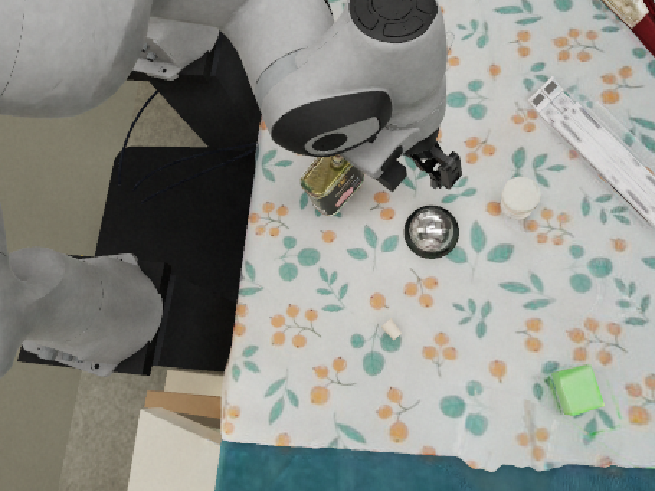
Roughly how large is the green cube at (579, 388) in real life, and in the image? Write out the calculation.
Actual size ≈ 5.6 cm
Endpoints: (558, 395), (597, 383)
Size in the image = √((597 - 558)² + (395 - 383)²) = 41 px
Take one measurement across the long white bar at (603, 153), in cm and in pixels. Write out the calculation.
Actual size ≈ 5.8 cm
Endpoints: (591, 166), (617, 140)
Size in the image = √((617 - 591)² + (166 - 140)²) = 37 px
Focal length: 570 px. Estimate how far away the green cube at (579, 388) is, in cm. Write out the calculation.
Depth = focal length × actual size / size in the image = 570 × 5.6 / 41 = 77.9 cm
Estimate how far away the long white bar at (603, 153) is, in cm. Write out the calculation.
Depth = focal length × actual size / size in the image = 570 × 5.8 / 37 = 89.4 cm
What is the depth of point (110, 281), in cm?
77.6
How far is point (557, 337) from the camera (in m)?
0.820
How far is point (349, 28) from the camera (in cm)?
45.2
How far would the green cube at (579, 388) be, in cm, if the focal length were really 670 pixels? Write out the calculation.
Depth = focal length × actual size / size in the image = 670 × 5.6 / 41 = 91.5 cm
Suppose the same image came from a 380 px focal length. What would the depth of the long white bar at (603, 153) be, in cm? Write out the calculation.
Depth = focal length × actual size / size in the image = 380 × 5.8 / 37 = 59.6 cm
